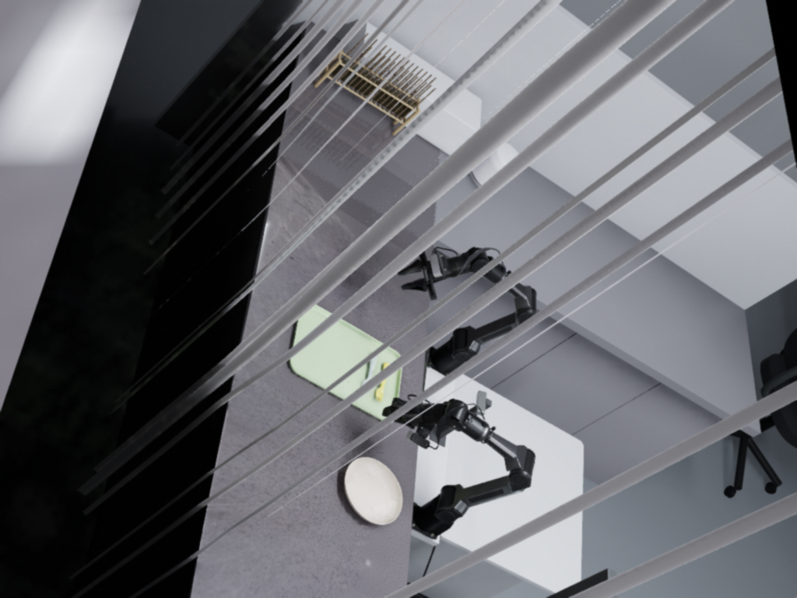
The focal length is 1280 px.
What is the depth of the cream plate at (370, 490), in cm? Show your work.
True span ≈ 19.1 cm
Edge pixels: (348, 466), (398, 516)
Apparent span = √((398 - 348)² + (516 - 466)²) = 71 px
Depth = focal length · true span / apparent span = 1280 · 19.1 / 71 = 344.3 cm
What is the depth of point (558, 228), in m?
4.76
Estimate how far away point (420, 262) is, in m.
3.69
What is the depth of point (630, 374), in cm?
490.3
